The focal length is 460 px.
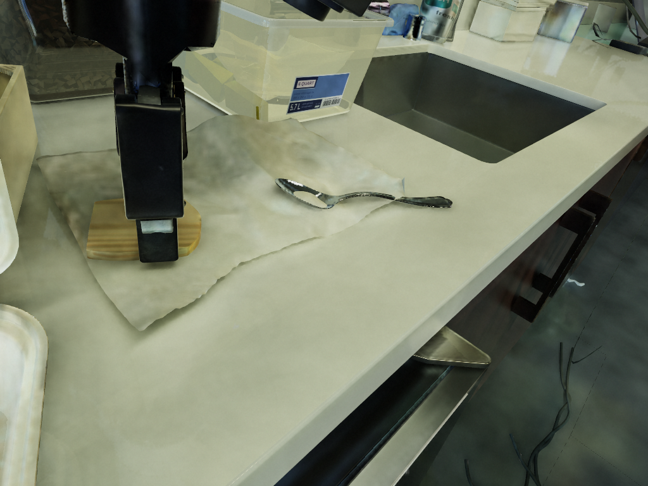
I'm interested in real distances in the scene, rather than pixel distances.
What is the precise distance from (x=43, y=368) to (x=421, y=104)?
1.132m

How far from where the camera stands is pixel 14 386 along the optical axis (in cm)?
18.6

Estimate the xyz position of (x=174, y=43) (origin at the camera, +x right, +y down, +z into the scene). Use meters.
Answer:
(-0.070, -0.093, 0.214)

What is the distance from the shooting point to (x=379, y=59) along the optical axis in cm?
96.8

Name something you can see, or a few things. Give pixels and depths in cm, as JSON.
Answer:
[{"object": "silver spoon", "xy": [327, 200], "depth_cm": 38.9}]

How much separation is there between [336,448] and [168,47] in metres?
0.230

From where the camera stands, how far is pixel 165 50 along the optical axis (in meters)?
0.213

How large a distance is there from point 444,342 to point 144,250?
22.0cm

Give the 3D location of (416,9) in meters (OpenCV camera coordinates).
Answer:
(0.224, -0.565, 1.109)

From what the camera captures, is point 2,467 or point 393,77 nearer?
point 2,467

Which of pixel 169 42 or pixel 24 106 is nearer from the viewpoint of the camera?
pixel 169 42

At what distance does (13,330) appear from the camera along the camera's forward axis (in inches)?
7.32

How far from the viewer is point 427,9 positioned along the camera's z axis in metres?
1.086

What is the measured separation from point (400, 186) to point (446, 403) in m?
0.195

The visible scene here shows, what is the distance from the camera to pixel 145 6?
0.657ft

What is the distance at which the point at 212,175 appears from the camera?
0.379 m

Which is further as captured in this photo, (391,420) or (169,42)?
(391,420)

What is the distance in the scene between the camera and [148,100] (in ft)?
0.646
